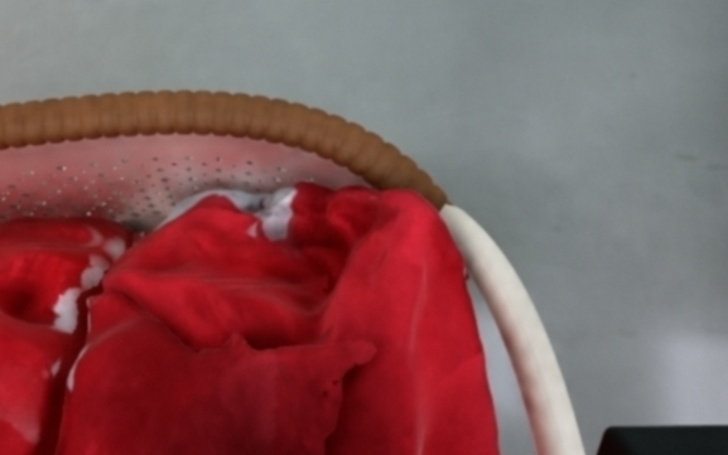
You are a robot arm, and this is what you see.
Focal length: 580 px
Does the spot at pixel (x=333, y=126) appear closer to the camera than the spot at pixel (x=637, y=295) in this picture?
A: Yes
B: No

A: Yes

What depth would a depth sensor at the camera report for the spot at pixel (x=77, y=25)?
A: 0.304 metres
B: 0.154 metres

A: 0.304 metres

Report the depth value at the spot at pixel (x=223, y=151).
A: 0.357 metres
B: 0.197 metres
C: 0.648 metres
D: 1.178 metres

B: 0.197 metres

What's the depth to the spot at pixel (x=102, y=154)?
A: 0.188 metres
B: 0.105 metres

A: 0.188 metres

